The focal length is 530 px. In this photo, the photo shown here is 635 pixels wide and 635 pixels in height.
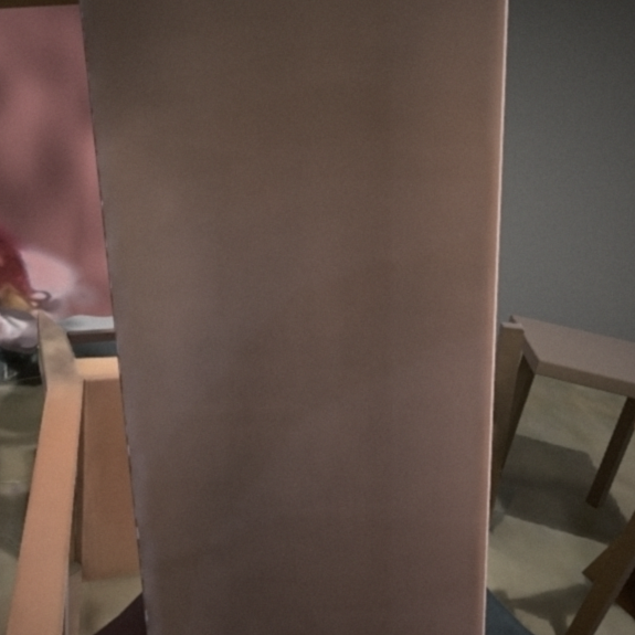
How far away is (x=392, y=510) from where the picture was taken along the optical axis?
43 millimetres

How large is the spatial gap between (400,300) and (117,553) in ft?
3.098

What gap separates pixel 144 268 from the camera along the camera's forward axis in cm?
4.0

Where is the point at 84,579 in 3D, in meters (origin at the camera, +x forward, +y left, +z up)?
(0.824, 0.371, -0.416)

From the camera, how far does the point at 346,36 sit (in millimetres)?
37

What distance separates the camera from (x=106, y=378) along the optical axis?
757mm

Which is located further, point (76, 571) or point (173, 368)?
point (76, 571)

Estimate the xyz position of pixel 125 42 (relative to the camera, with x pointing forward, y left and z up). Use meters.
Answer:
(0.037, 0.014, 0.019)

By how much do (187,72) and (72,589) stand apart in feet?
3.016

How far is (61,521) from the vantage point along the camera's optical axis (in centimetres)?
46.4

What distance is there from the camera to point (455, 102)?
0.038m

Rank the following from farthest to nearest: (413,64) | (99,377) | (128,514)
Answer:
(128,514) > (99,377) > (413,64)

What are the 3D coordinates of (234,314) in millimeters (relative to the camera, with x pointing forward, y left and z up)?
(41, 6, 0)

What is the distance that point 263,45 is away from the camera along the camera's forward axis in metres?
0.037

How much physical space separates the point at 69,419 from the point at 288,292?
67.7 cm

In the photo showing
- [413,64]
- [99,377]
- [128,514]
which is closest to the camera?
[413,64]

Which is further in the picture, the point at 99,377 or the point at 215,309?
the point at 99,377

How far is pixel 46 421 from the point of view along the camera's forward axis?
622 mm

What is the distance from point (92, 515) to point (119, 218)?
888 millimetres

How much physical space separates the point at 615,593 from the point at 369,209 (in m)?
1.015

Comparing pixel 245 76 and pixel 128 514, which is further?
pixel 128 514

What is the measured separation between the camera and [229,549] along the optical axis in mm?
44

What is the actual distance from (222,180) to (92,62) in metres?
0.012
